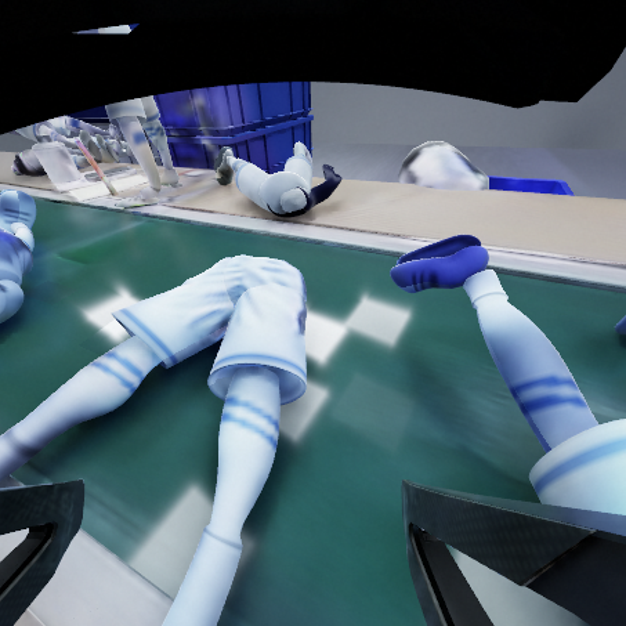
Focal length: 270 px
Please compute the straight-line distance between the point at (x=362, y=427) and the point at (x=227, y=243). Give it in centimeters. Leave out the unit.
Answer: 37.4
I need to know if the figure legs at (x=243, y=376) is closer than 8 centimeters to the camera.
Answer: no
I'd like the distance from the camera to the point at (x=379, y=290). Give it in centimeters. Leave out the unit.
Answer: 34.7
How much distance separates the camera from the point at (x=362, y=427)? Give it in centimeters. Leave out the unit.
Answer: 21.0
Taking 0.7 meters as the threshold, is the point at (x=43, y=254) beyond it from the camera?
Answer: no
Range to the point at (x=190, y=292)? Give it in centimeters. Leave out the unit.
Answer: 23.9
